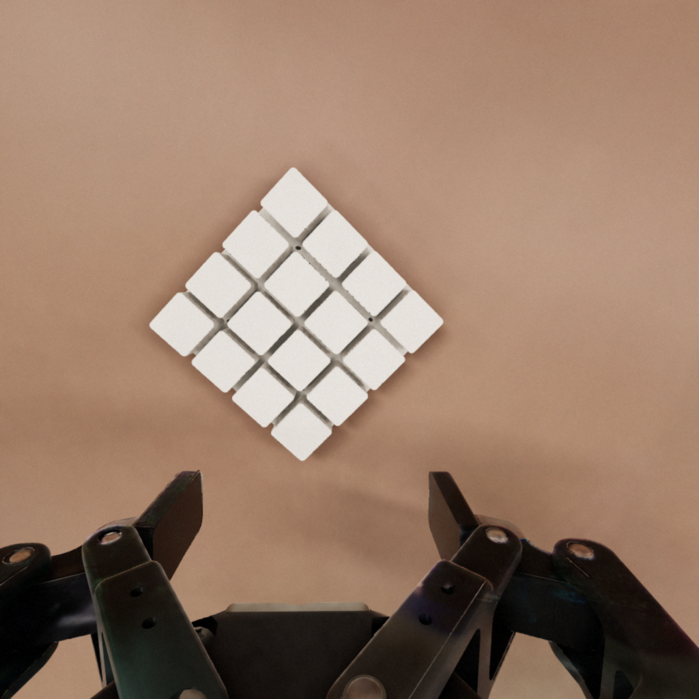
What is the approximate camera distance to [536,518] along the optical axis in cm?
28.2

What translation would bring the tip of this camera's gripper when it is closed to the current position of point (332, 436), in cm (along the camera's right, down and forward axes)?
(-0.1, 0.6, 11.0)

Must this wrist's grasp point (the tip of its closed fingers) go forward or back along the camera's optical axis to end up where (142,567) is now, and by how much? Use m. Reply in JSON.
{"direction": "back", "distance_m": 0.076}

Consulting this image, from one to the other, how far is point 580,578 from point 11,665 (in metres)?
0.130

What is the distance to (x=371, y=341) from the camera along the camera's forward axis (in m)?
0.230

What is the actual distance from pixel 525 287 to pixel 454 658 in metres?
0.232

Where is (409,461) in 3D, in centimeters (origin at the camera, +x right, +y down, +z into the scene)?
(4.2, 7.8, 27.1)

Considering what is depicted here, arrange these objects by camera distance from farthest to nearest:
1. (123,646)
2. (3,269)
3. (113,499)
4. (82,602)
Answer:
1. (113,499)
2. (3,269)
3. (82,602)
4. (123,646)

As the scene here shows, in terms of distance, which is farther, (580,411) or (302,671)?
(580,411)

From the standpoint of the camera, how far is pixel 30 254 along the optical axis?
0.789 feet

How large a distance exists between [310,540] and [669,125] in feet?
1.180

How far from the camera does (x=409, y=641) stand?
65mm

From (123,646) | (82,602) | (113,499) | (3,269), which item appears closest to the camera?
(123,646)

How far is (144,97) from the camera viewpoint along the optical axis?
0.228 metres

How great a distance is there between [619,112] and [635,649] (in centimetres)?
28.5

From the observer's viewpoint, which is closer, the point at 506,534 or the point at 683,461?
the point at 506,534

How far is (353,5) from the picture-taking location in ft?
0.732

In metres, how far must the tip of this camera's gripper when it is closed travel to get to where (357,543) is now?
0.153

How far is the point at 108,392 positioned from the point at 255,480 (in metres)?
0.114

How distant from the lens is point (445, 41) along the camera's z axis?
8.96 inches

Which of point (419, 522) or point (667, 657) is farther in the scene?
point (419, 522)

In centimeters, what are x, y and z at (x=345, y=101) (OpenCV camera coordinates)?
(-0.3, -14.9, 23.1)

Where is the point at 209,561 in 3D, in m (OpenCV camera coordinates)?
(-0.102, 0.154, 0.280)

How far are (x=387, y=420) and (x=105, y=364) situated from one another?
0.191 m

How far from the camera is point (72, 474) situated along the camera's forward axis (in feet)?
0.871

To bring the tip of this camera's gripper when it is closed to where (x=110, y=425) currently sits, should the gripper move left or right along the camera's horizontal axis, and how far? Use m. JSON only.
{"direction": "left", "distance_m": 0.150}

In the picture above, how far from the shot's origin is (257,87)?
0.229 m
